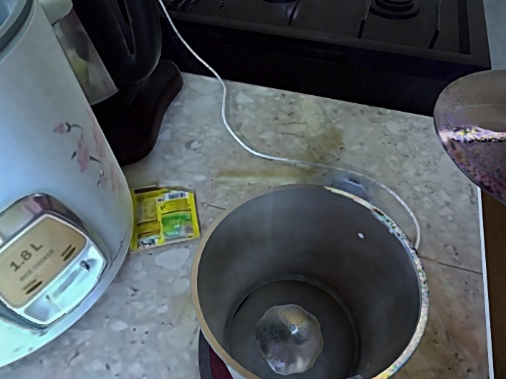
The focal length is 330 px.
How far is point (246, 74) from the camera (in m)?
0.541
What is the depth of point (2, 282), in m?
0.179
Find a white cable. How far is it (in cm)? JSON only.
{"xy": [292, 160], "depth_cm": 38.1}
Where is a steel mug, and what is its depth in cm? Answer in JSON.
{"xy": [318, 244], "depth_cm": 24.7}
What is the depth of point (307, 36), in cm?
47.1
